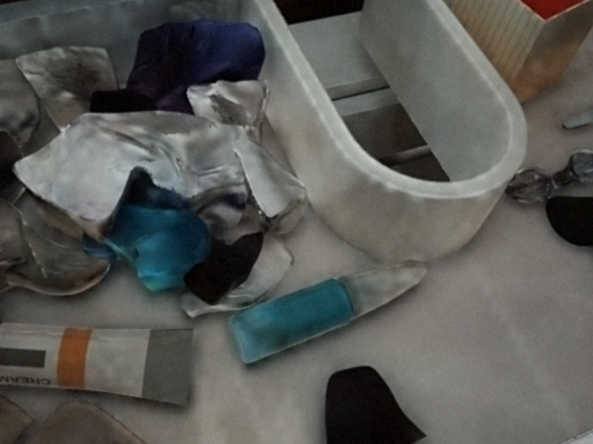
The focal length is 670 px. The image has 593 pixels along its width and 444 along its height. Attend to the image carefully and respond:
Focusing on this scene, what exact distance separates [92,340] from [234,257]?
0.282 feet

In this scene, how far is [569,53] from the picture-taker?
0.472 m

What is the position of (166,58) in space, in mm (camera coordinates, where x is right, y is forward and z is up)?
(-78, 399, 99)

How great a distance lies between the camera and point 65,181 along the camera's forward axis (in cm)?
34.3

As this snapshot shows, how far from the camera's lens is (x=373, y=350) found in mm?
371

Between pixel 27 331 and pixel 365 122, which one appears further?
pixel 365 122

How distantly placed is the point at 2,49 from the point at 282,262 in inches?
8.21

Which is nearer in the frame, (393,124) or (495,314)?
(495,314)

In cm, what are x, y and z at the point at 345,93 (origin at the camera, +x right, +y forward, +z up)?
(4.0, 54.8, 10.6)

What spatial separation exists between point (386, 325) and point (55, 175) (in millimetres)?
198

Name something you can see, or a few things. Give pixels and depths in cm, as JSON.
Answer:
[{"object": "white wrapper", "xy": [267, 183], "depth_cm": 36.0}, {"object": "small teal bottle", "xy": [262, 325], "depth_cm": 34.2}]

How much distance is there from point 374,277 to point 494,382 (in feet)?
0.289

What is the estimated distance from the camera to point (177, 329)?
13.68 inches

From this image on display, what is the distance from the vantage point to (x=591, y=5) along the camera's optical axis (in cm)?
43.1

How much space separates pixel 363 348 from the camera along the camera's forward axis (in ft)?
1.217

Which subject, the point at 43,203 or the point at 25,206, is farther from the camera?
the point at 25,206

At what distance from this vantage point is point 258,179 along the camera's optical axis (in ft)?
1.176

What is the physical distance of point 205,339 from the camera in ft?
1.188
